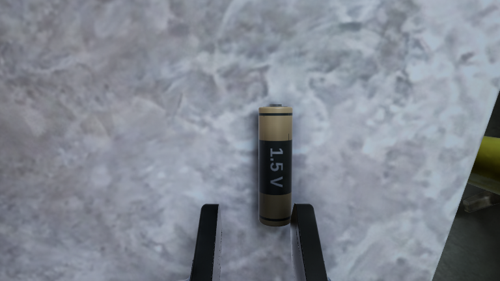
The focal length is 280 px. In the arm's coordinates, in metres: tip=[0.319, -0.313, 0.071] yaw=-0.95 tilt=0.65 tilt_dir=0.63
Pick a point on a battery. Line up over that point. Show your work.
Battery: at (281, 131)
Going straight down, the gripper lands at: (256, 201)
Error right in the picture: about 0.009 m
Error up in the picture: about 0.033 m
Picture right, in the arm's axes = (cos(yaw), sin(yaw)) = (cos(-0.95), sin(-0.95)) = (0.582, -0.813)
Picture up, in the arm's axes = (-sin(yaw), cos(yaw)) = (0.813, 0.582)
Move = error right * picture right + error up * picture up = 0.009 * (0.582, -0.813) + 0.033 * (0.813, 0.582) = (0.032, 0.012) m
Goal = tip + move = (0.319, -0.313) + (0.032, 0.012) = (0.351, -0.301) m
Length of the move = sqrt(0.032^2 + 0.012^2) = 0.034 m
Lined up before moving (within 0.02 m)? 0.034 >= 0.02, so no
